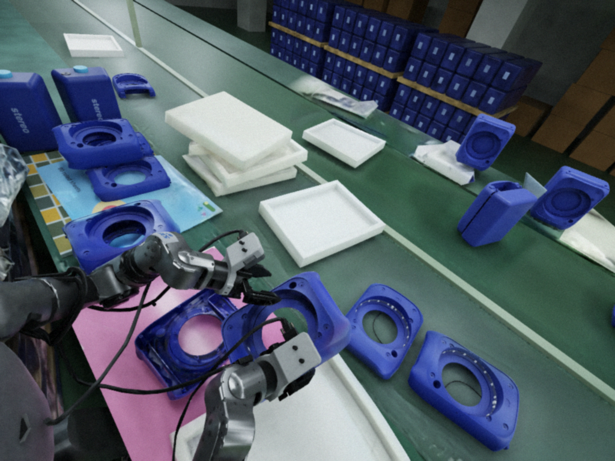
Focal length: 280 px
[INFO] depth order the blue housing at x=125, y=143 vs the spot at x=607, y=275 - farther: the spot at x=607, y=275
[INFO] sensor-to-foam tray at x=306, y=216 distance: 1.005 metres
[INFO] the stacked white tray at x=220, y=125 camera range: 1.015 metres
